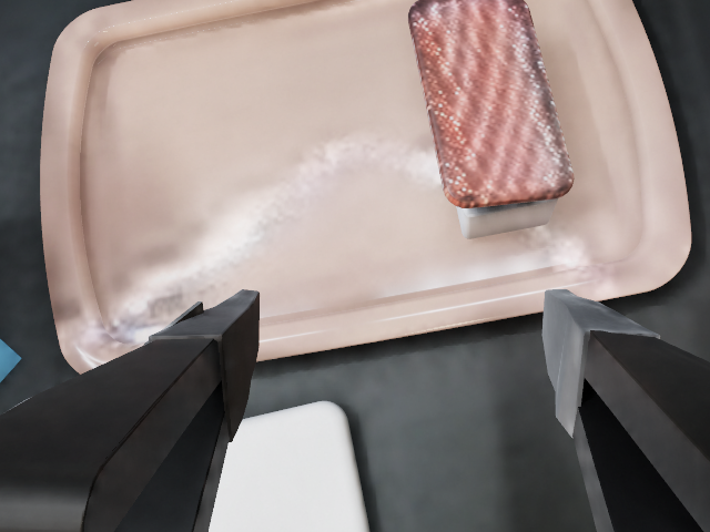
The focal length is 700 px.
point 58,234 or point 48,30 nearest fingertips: point 58,234
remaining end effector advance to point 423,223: 9.4 cm
